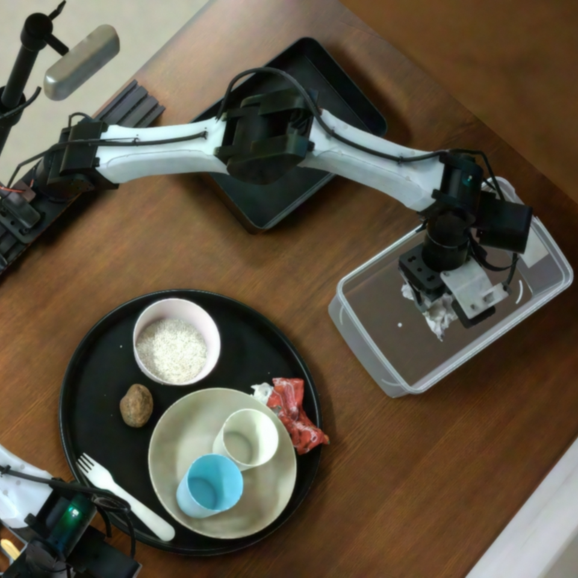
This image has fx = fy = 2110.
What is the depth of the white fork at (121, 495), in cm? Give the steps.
Physical span ≈ 13.9 cm
Opposite edges: (91, 469), (171, 539)
Span in the image = sqrt((171 - 91)^2 + (539 - 469)^2) = 106 px
Distance from the camera = focal length * physical span / span in the image = 2110 * 13.9 / 106 = 276.7 cm
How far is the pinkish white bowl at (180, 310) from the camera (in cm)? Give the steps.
Physical span ≈ 11.6 cm
Opposite edges: (133, 341), (220, 341)
Span in the image = 220 - 133 = 87 px
Distance from the camera = focal length * physical span / span in the image = 2110 * 11.6 / 87 = 281.3 cm
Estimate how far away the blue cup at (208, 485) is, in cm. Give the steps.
Physical span ≈ 7.5 cm
Opposite edges: (199, 457), (217, 512)
Span in the image = sqrt((217 - 199)^2 + (512 - 457)^2) = 58 px
Distance from the camera = focal length * physical span / span in the image = 2110 * 7.5 / 58 = 272.8 cm
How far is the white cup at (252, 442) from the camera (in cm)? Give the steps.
Physical span ≈ 7.7 cm
Opposite edges: (224, 424), (272, 455)
Span in the image = sqrt((272 - 224)^2 + (455 - 424)^2) = 57 px
Distance from the camera = focal length * physical span / span in the image = 2110 * 7.7 / 57 = 285.0 cm
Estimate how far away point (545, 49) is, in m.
2.861
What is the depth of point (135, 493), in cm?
276.4
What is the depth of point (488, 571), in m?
2.768
